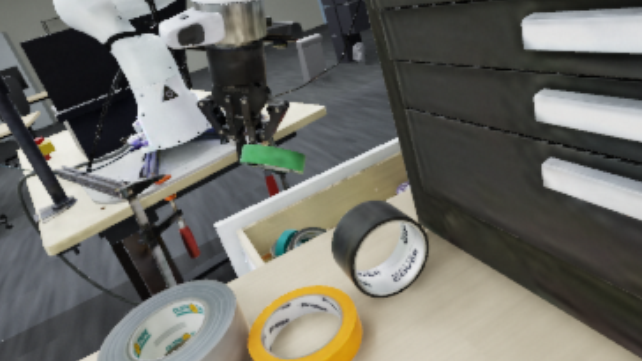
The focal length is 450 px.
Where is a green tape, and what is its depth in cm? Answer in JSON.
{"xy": [277, 161], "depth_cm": 59.7}
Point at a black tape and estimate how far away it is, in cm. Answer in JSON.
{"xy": [403, 272], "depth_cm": 47.1}
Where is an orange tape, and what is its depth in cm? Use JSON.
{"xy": [274, 317], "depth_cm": 45.0}
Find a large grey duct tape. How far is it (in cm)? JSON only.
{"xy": [216, 312], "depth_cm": 43.6}
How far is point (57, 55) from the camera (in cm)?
119.7
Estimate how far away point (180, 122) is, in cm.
100.3
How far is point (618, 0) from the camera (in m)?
0.224
